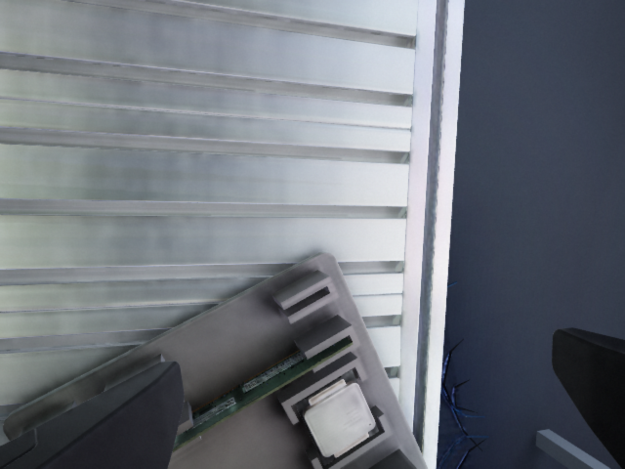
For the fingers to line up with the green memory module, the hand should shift seven centimetres to the left.
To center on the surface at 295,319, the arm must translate left.
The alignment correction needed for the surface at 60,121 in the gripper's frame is fifteen centimetres to the left and six centimetres up.
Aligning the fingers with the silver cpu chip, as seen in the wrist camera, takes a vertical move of twelve centimetres down.
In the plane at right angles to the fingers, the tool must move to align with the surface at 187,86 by nine centimetres to the left and eight centimetres up.
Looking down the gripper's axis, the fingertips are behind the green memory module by fifteen centimetres.
